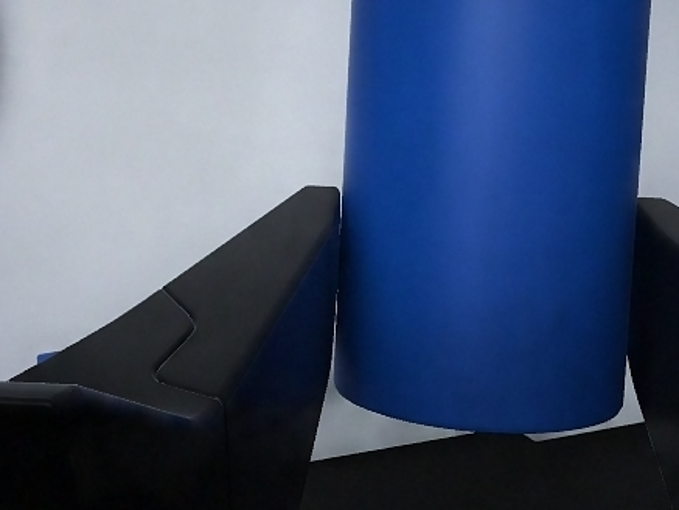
camera depth of the thick blue cylinder located at <448, 300>: 9.3 centimetres
pixel <438, 437> depth value: 20.7 centimetres
distance from camera to pixel <648, 302>: 9.7 centimetres
camera-to-pixel <45, 176> distance: 16.7 centimetres
